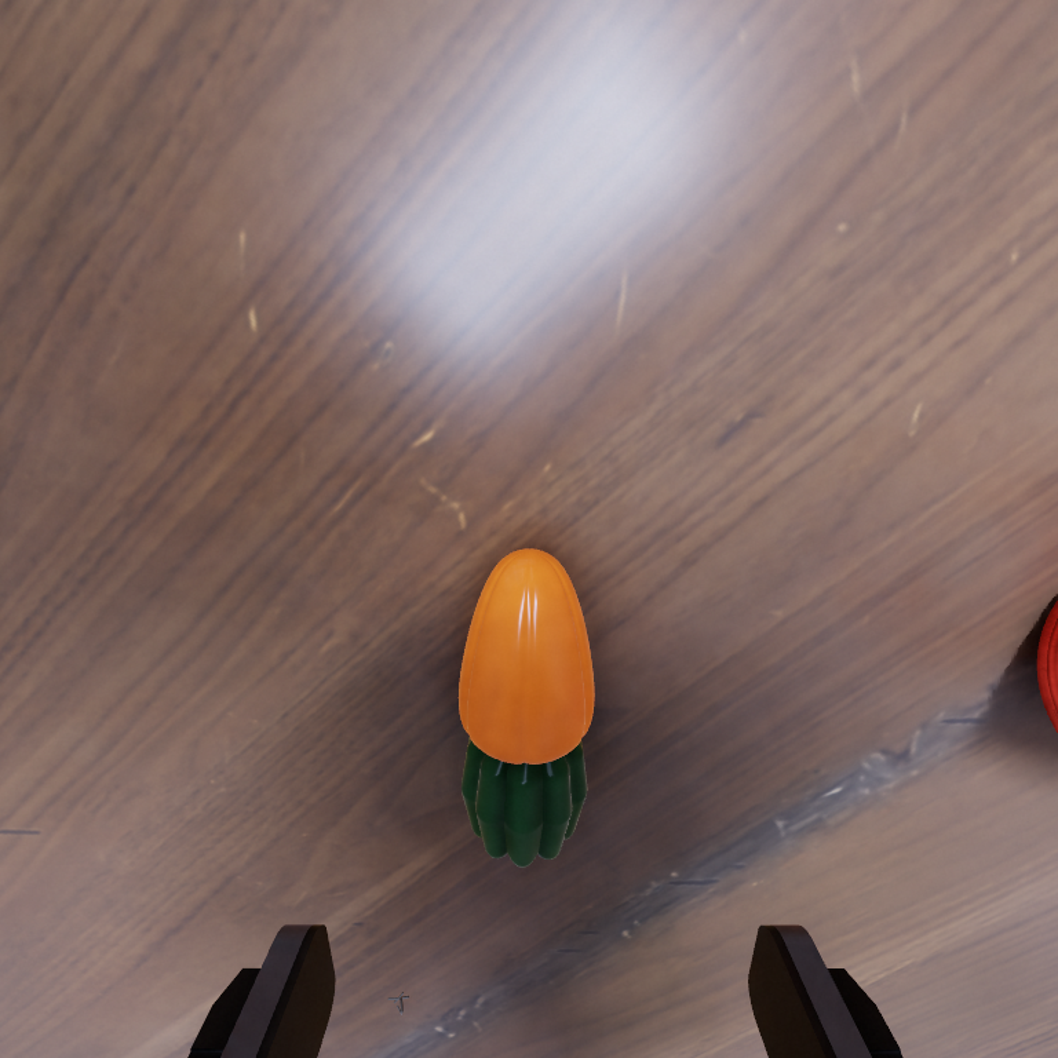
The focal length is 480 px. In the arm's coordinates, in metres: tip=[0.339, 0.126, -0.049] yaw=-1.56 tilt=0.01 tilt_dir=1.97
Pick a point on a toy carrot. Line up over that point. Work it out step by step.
Toy carrot: at (522, 671)
Spot straight below the gripper: (539, 774)
Offset right in the image ≈ -0.005 m
Offset up in the image ≈ 0.033 m
Image right, in the arm's axes = (cos(yaw), sin(yaw)) = (cos(-1.56), sin(-1.56)) = (0.011, -1.000)
Image up, in the arm's axes = (-sin(yaw), cos(yaw)) = (1.000, 0.011)
Move = offset right · image right + offset up · image up = -0.005 · (0.011, -1.000) + 0.033 · (1.000, 0.011) = (0.033, 0.005) m
Goal = tip + move = (0.339, 0.126) + (0.033, 0.005) = (0.372, 0.131) m
Distance to move = √(0.033² + 0.005²) = 0.033 m
Lined up before moving (within 0.02 m)? 0.033 ≥ 0.02, so no
